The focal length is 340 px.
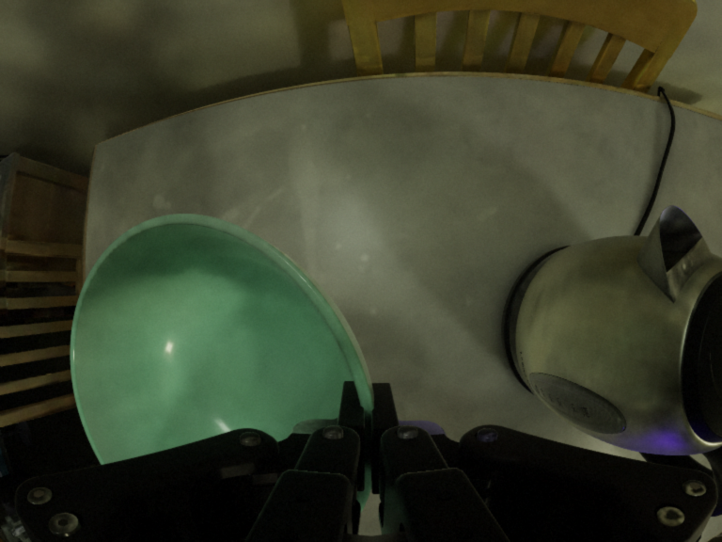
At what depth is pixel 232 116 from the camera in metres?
0.351

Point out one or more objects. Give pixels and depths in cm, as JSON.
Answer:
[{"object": "wooden chair", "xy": [23, 246], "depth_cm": 49.6}, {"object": "black power cord", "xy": [672, 127], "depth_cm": 26.1}]

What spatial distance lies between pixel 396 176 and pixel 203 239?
0.235 m

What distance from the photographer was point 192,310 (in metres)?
0.168

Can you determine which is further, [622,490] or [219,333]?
[219,333]

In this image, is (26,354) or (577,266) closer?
(577,266)

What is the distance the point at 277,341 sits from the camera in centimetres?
16.9

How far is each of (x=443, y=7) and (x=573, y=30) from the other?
167mm

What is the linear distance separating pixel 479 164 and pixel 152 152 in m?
0.401

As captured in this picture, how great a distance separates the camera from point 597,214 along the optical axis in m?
0.293

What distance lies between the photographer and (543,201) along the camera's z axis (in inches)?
11.88

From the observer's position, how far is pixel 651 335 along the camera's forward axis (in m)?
0.115

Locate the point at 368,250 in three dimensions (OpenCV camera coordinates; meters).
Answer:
(0.008, -0.020, 0.324)

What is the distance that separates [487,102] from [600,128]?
141mm

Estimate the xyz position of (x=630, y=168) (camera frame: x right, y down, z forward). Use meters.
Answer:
(0.310, -0.117, 0.287)

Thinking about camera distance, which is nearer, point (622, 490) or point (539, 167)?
point (622, 490)

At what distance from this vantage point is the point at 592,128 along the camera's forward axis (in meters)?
0.294

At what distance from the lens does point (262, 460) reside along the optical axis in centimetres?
6.0
